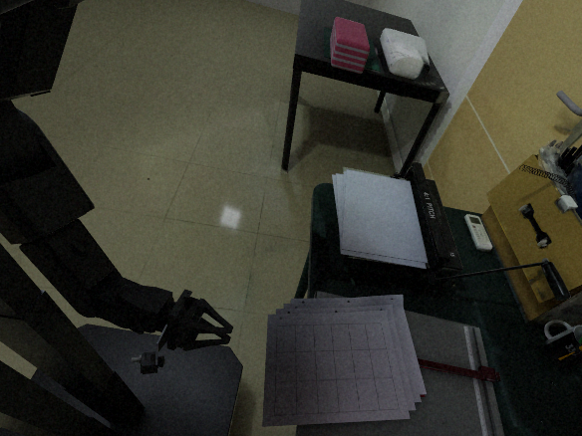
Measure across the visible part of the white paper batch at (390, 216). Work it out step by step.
True size ~ 22.6 cm
Edge pixels: (343, 209), (418, 221)
Apparent size = sqrt((418 - 343)**2 + (221 - 209)**2) = 76 px
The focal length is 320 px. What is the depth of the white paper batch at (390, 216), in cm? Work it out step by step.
Depth = focal length * true size / apparent size = 320 * 22.6 / 76 = 95.2 cm
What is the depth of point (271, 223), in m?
1.879
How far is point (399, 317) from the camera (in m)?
0.736
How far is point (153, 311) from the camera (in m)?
0.524
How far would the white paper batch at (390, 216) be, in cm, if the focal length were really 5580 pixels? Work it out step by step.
Depth = focal length * true size / apparent size = 5580 * 22.6 / 76 = 1659.3 cm
